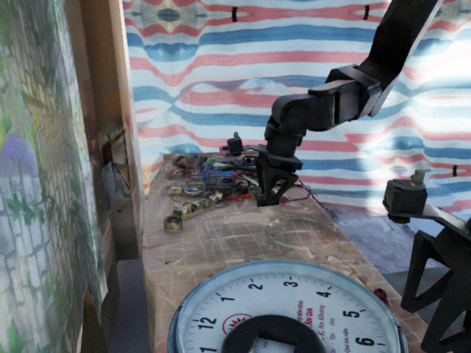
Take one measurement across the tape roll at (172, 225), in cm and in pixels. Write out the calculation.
Actual size ≈ 4.2 cm
Opposite edges: (163, 223), (182, 223)
Size in pixels = 182 − 163 = 19 px
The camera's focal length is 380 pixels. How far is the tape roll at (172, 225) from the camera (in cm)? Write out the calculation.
Distance = focal length × actual size ÷ size in pixels = 380 × 4.2 ÷ 19 = 84.0 cm
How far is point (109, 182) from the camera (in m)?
1.486
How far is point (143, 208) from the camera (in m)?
2.109
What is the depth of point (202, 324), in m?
0.503
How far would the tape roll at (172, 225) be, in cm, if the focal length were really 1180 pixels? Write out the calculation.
Distance = focal length × actual size ÷ size in pixels = 1180 × 4.2 ÷ 19 = 260.8 cm
